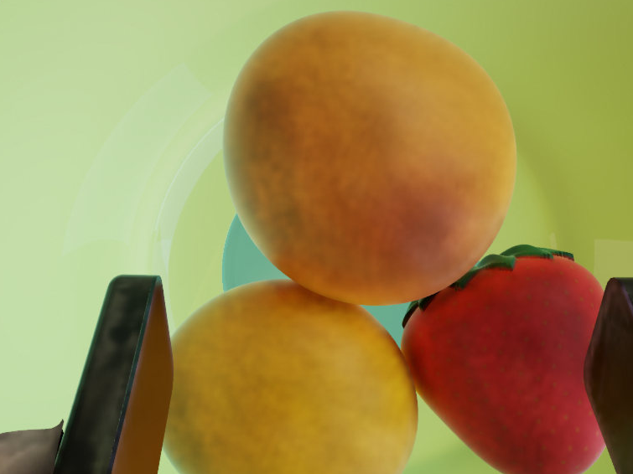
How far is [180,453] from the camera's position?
160 millimetres

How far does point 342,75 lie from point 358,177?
0.058 ft

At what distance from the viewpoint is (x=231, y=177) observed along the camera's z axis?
15.6 cm

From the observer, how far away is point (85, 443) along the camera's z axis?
0.293 ft

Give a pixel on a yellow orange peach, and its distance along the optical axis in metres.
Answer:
(379, 190), 0.138 metres

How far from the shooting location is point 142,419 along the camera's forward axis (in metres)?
0.102

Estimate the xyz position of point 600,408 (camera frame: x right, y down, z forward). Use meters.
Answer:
(0.042, 0.025, 0.121)

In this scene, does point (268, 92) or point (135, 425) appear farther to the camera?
point (268, 92)

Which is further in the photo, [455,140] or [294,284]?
[294,284]

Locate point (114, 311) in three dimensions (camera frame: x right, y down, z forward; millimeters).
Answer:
(-26, 10, 107)

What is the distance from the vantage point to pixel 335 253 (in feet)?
0.472

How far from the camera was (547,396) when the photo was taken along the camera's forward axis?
0.518 ft

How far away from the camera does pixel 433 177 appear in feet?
0.462

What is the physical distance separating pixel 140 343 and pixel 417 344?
8.0 centimetres

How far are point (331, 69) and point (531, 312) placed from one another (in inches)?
2.39

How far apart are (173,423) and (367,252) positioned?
5.2 cm

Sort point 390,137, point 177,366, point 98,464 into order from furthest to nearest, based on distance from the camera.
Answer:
point 177,366
point 390,137
point 98,464

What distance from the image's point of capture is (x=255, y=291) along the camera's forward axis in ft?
0.548
